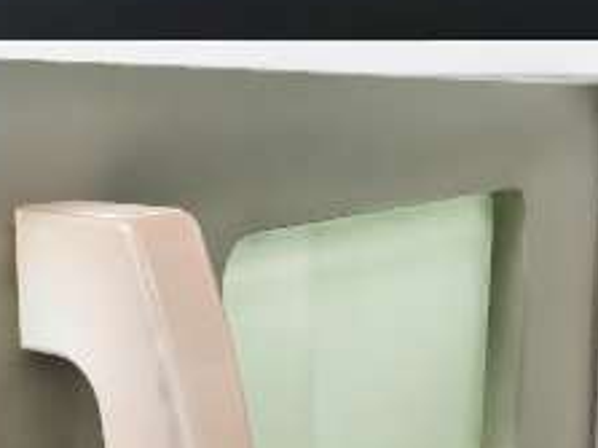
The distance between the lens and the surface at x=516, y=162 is 25.8cm.
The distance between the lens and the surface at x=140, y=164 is 15.5cm.
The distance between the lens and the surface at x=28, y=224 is 13.5cm.
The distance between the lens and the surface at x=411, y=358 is 24.3cm.
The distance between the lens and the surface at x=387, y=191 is 21.2cm.
